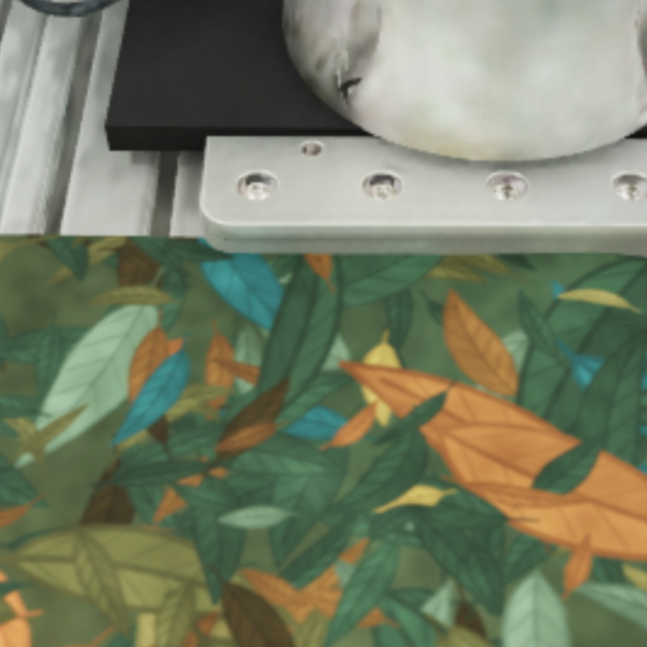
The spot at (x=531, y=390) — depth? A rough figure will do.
41 centimetres.

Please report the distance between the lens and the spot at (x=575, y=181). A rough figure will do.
About 46 centimetres.

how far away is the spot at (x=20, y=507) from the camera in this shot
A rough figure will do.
Somewhere near 39 centimetres.

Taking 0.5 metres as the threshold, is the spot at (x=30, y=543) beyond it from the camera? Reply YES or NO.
NO

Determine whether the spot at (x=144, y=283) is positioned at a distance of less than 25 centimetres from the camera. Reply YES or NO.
NO

